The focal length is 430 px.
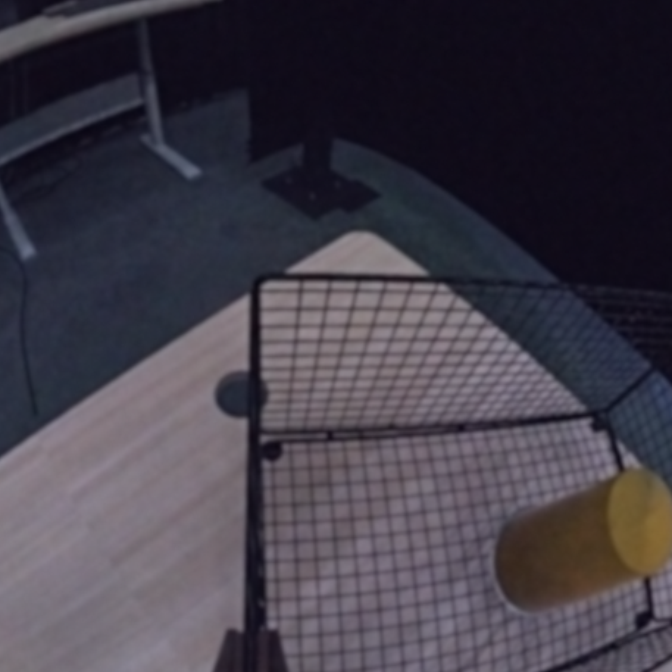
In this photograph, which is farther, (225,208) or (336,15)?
(225,208)

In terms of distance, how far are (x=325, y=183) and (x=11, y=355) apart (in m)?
1.297

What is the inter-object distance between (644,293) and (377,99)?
1.476m

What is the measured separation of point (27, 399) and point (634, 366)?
78.07 inches

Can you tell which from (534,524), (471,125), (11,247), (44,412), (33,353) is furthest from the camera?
(11,247)

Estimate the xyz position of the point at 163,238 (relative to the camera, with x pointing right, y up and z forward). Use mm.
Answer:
(-582, 340, 1383)

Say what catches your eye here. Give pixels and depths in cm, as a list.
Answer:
- black wire basket [252, 534]: 11.8 cm
- yellow cylinder [543, 580]: 21.4 cm

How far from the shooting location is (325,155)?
153.8cm

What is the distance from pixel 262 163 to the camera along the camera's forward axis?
1718 mm

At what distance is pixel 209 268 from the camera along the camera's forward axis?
4.344 feet

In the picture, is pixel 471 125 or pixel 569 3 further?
pixel 471 125

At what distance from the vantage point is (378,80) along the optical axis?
1.377m

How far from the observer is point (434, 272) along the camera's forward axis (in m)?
1.446

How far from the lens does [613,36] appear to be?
0.708 m

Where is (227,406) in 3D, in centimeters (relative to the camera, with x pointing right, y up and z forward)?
(-27.1, -17.8, 105.5)

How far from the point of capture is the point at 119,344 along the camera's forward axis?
3.650 ft

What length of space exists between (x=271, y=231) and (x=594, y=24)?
3.917ft

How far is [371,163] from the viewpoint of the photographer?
1.815 meters
